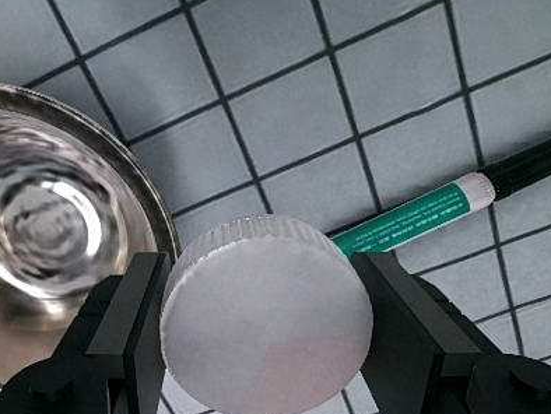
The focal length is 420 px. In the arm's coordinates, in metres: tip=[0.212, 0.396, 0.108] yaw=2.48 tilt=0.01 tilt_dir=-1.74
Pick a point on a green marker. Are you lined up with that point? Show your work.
Green marker: pixel (481, 190)
Spot straight below the gripper: (240, 179)
Offset right in the image ≈ 0.102 m
Offset up in the image ≈ -0.001 m
Image right, in the arm's axes = (cos(yaw), sin(yaw)) = (cos(2.48), sin(2.48)) = (-0.789, 0.614)
Image up, in the arm's axes = (-sin(yaw), cos(yaw)) = (-0.614, -0.789)
Move = offset right × image right + offset up × image up = 0.102 × (-0.789, 0.614) + (-0.001) × (-0.614, -0.789) = (-0.080, 0.063) m
Target = tip + move = (0.212, 0.396) + (-0.080, 0.063) = (0.132, 0.459) m
Distance to move = √((-0.080)² + 0.063²) = 0.102 m
Lined up (within 0.02 m)? 0.102 ≥ 0.02, so no
